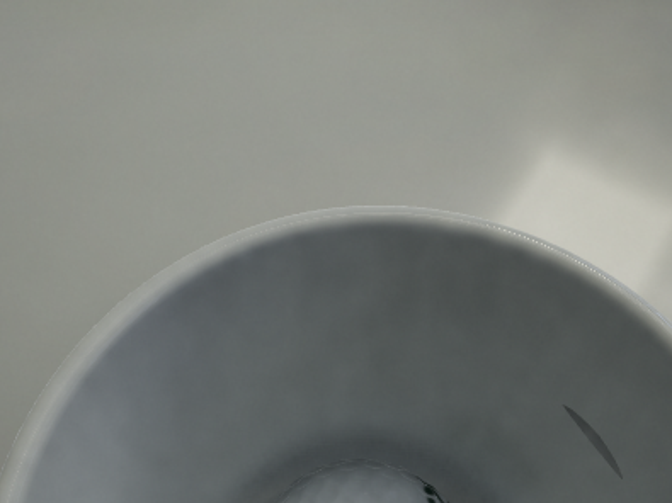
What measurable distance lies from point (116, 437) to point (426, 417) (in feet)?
0.194

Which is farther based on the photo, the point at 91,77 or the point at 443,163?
the point at 91,77

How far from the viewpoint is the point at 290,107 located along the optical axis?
10.69 inches

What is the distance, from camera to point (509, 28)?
0.295 meters

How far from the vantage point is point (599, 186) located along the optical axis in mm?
249

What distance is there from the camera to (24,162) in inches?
10.14

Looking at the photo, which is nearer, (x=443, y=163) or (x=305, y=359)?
(x=305, y=359)

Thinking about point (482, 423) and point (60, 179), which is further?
point (60, 179)

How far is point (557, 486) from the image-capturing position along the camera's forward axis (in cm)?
11.2

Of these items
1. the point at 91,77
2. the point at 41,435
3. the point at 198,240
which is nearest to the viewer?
the point at 41,435

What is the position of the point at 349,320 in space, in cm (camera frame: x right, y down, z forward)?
(0.2, 1.0, 10.7)

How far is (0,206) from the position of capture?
0.246 m

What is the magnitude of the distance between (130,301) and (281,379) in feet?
0.123

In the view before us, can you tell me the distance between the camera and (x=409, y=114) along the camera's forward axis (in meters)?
0.269

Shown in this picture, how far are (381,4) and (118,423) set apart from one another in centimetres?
25.3

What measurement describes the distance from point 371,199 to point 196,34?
0.357 feet

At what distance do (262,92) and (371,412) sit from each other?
17.5 centimetres

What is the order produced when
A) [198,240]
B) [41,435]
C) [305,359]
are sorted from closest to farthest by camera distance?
[41,435] < [305,359] < [198,240]

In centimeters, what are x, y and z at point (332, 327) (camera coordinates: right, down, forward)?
(-0.1, 1.2, 10.8)

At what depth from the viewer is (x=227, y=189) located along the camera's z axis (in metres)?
0.250

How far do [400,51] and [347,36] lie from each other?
0.023 m

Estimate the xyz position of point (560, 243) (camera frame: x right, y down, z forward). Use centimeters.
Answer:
(7.4, -0.2, 23.6)

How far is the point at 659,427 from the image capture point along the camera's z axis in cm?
8.7
